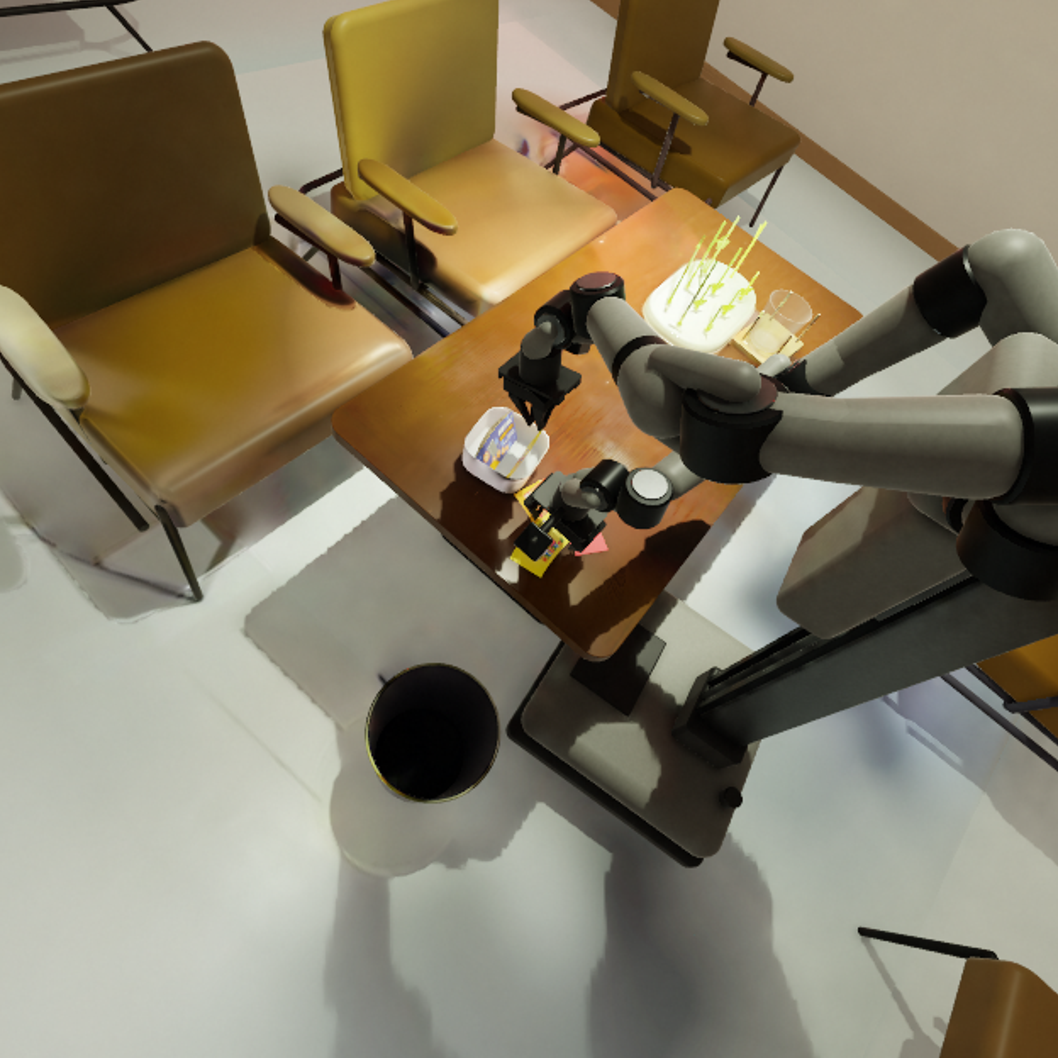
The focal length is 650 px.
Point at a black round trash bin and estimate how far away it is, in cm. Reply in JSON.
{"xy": [426, 743], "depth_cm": 141.6}
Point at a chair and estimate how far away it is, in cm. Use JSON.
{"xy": [190, 387], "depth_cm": 126.8}
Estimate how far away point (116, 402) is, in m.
1.219
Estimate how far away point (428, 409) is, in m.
1.126
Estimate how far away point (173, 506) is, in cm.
116.0
